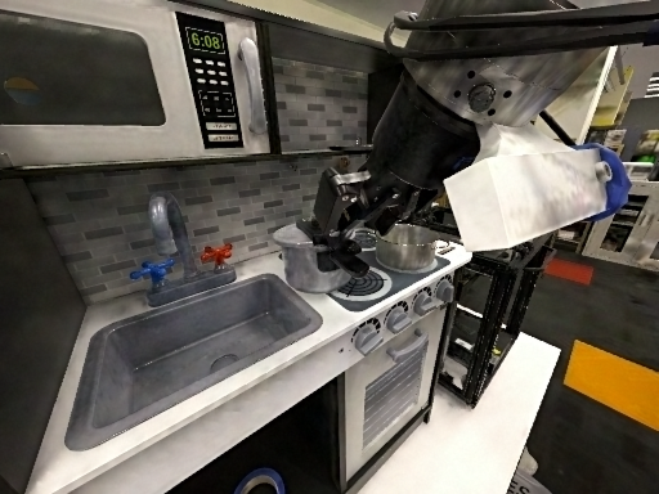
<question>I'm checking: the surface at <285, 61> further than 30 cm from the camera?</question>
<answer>yep</answer>
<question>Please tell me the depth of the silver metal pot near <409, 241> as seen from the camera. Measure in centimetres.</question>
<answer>About 52.9 cm.</answer>
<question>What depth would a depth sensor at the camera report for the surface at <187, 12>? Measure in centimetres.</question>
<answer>Somewhere near 25.5 cm.</answer>
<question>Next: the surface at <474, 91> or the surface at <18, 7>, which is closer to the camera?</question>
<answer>That's the surface at <474, 91>.</answer>
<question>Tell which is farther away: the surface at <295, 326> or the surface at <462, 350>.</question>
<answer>It would be the surface at <462, 350>.</answer>
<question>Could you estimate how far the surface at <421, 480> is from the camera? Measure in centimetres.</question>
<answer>I'd say 57.5 cm.</answer>
